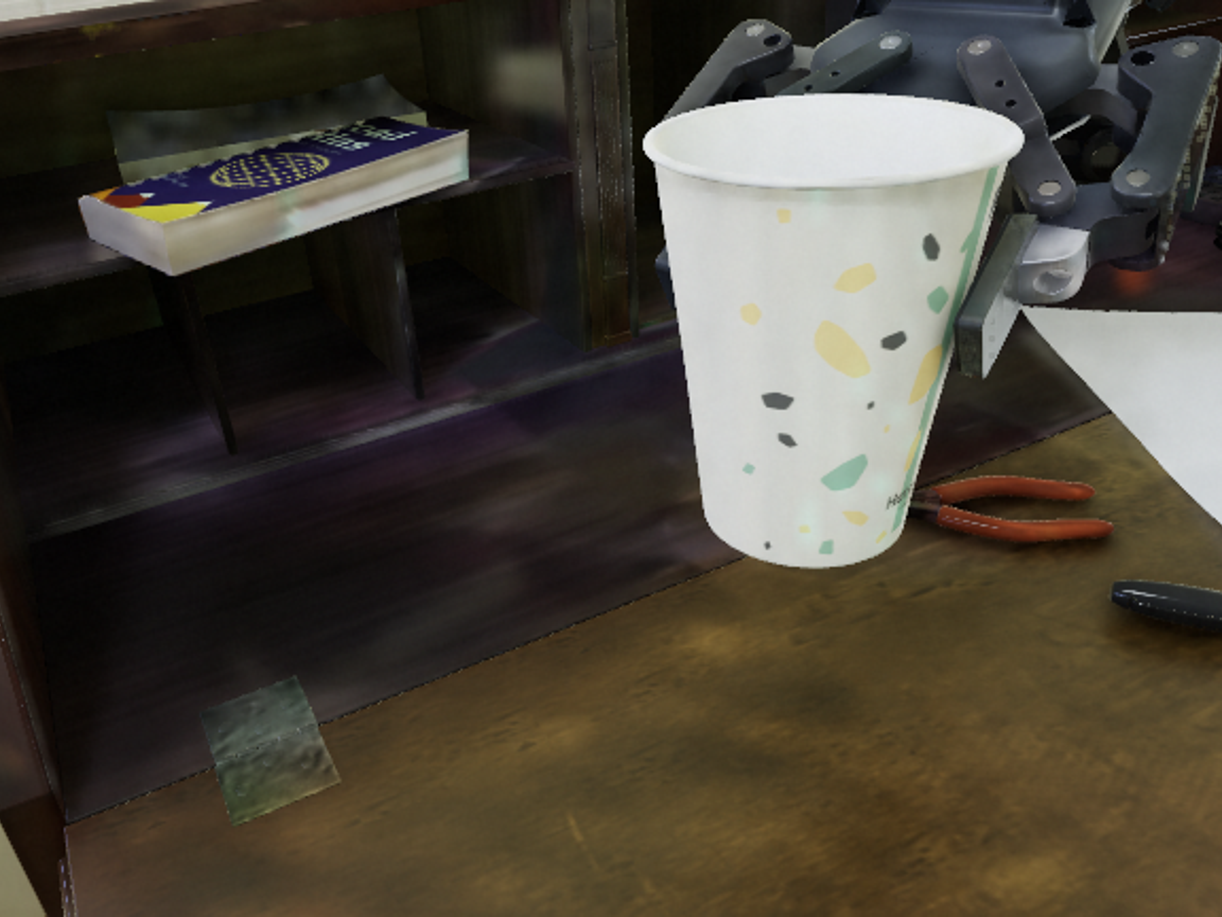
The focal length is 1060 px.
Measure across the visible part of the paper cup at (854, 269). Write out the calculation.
Actual span ≈ 12.5 cm
Edge pixels: (825, 93), (899, 534)
Span in the image = √((899 − 825)² + (534 − 93)²) = 447 px
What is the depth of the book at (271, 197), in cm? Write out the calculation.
Actual span ≈ 20.7 cm
Edge pixels: (100, 244), (466, 145)
Span in the image = √((466 − 100)² + (244 − 145)²) = 379 px
Distance from the camera = focal length × actual span / span in the image = 1060 × 20.7 / 379 = 57.9 cm
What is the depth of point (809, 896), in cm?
35.5
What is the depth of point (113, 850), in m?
0.390
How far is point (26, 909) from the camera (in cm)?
103.9
